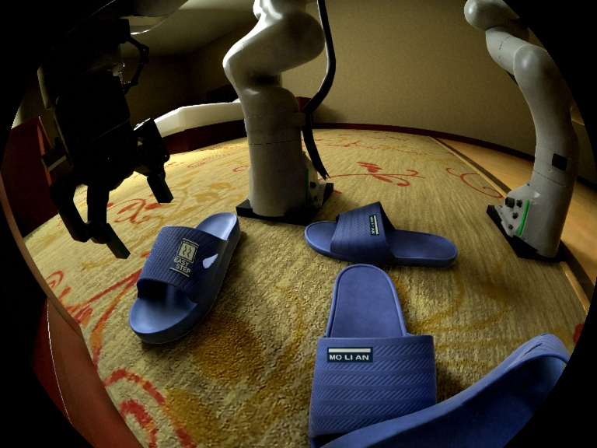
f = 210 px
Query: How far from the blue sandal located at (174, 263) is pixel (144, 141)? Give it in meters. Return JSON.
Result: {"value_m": 0.153}
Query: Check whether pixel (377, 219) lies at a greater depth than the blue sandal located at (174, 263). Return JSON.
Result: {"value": true}
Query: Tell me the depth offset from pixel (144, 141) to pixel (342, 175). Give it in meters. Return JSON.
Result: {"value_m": 0.502}
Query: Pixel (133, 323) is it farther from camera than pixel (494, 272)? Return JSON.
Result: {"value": false}
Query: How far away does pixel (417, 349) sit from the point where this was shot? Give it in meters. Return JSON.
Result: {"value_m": 0.107}
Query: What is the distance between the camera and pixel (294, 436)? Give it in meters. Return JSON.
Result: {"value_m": 0.105}
